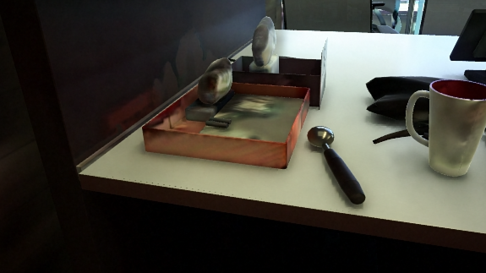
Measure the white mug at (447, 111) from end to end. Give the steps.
Actual span: about 12.7 cm
Edge pixels: (428, 158), (461, 80)
Span in pixels = sqrt((461 - 428)^2 + (158 - 80)^2) = 85 px
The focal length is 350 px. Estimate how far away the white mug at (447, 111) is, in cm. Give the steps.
Distance from the camera = focal length * actual span / span in pixels = 350 * 12.7 / 85 = 52.3 cm
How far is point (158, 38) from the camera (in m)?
0.736
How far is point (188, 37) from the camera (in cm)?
86.5
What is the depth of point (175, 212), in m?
0.872
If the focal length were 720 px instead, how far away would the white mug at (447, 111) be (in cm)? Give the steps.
Distance from the camera = focal length * actual span / span in pixels = 720 * 12.7 / 85 = 107.6 cm
